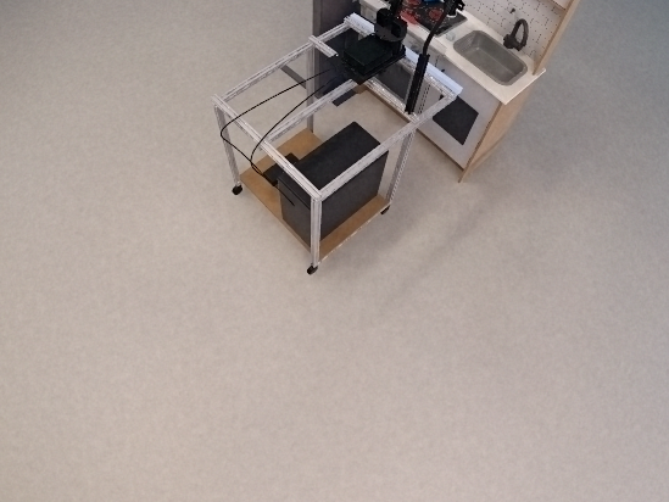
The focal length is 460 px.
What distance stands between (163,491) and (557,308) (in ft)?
5.261

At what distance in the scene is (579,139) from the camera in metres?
1.978

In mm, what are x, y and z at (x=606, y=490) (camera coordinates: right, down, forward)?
(1068, 905, 1379)

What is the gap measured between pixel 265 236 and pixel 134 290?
0.535 metres

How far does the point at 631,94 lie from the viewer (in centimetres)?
215.4

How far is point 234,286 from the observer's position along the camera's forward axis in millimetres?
1614

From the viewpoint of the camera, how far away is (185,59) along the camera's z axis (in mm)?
2035

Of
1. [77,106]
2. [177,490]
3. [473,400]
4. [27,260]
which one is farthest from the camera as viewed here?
[77,106]

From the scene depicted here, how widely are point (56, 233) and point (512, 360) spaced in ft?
6.156

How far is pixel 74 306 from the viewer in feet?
5.071

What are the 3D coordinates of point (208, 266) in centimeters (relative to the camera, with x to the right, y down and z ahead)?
(-46.2, 5.5, 163.8)

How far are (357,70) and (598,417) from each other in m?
1.524

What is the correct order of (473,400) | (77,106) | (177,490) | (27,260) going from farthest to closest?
1. (77,106)
2. (27,260)
3. (473,400)
4. (177,490)

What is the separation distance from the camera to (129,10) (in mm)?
2193

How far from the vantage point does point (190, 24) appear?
7.010 feet

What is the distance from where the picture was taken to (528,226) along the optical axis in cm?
177.6

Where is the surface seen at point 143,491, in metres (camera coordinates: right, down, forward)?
(-0.647, 0.826, 1.314)

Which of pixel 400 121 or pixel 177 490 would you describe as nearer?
pixel 177 490

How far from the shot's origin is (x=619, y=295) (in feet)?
5.523

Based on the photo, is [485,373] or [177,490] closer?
[177,490]

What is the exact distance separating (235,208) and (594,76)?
208.0 cm

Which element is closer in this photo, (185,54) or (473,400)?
(473,400)

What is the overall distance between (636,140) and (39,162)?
298.6cm
